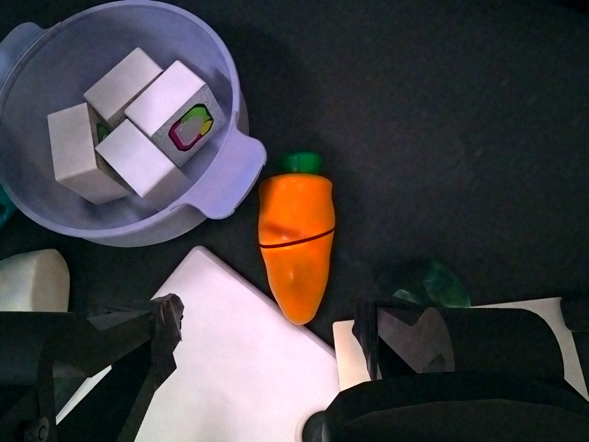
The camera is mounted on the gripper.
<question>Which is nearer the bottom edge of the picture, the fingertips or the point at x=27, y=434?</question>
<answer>The point at x=27, y=434 is closer to the bottom edge than the fingertips.</answer>
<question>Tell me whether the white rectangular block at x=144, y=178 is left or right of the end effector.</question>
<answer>The white rectangular block at x=144, y=178? left.</answer>
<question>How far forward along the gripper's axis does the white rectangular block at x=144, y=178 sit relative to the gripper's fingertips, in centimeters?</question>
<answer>The white rectangular block at x=144, y=178 is 6.2 centimeters ahead.</answer>
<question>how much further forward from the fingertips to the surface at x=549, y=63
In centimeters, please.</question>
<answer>It's 10.8 centimeters.</answer>
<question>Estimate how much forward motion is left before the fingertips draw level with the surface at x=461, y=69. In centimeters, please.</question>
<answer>About 11.4 centimeters.</answer>
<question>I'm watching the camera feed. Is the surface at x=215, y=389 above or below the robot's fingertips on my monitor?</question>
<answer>In the shot, the surface at x=215, y=389 is below the robot's fingertips.</answer>
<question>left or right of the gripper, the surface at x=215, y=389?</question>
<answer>Left, judging by the image.</answer>
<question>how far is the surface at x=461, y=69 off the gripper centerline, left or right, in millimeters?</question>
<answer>It's 98 millimeters right.</answer>
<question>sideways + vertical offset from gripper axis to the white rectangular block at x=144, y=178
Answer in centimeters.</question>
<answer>Go 6.0 centimeters left and 4.2 centimeters up.</answer>
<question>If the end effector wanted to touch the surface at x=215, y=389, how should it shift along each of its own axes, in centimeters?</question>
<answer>It's 2.9 centimeters left, 5.6 centimeters down and 5.7 centimeters forward in the gripper's frame.</answer>
